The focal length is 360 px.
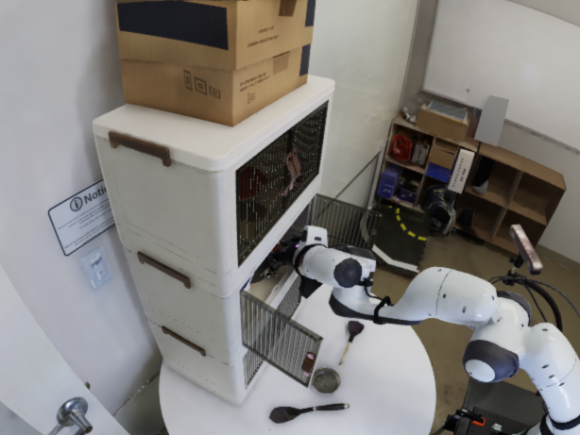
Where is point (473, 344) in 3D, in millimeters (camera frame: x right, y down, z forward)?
(359, 248, 601)

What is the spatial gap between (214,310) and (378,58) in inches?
69.74

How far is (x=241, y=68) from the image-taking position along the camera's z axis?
485mm

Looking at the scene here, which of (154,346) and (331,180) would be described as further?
(331,180)

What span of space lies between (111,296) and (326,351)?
0.706 meters

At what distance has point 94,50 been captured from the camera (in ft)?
1.809

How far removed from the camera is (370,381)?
3.452 feet

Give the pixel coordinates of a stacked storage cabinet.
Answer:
(264, 177)

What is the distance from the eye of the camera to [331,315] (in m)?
1.262

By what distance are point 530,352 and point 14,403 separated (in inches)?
39.75

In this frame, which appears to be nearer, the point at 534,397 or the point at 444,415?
the point at 534,397

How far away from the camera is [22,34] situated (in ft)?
1.352

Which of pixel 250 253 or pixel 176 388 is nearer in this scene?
pixel 250 253

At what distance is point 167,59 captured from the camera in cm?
50.9

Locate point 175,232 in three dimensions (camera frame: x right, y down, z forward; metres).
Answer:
(-0.196, 0.026, 0.585)

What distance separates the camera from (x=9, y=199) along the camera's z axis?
1.678 feet

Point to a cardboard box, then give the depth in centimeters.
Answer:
[162, 26], 47.8 centimeters

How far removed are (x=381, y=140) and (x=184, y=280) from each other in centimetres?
226.0

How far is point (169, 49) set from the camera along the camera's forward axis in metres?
0.497
